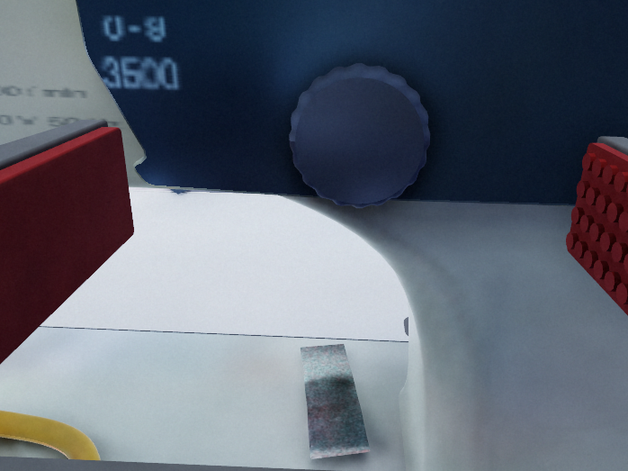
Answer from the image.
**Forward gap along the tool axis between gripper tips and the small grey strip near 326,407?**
Approximately 94 millimeters

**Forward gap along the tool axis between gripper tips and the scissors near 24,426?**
Approximately 69 millimeters

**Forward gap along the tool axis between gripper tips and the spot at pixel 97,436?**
Approximately 75 millimeters

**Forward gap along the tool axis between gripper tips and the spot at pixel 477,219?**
Approximately 25 millimeters

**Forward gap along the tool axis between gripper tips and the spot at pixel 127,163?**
Approximately 24 millimeters

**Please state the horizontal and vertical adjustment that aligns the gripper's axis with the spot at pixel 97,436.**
Left 118 millimeters; down 154 millimeters

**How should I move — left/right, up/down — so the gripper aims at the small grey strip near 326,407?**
Left 11 millimeters; down 151 millimeters

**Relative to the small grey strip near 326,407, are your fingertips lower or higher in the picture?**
Higher

